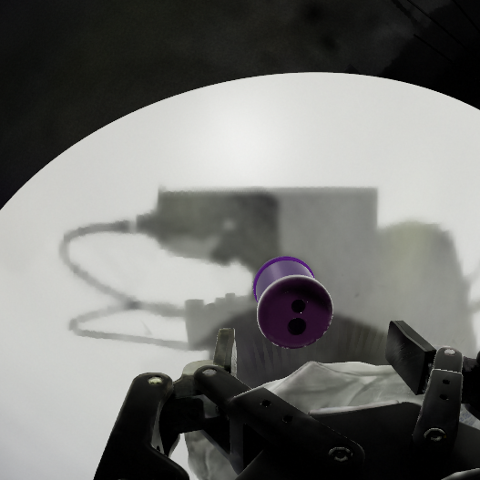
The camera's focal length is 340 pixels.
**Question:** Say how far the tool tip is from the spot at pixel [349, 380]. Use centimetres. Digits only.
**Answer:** 5.2

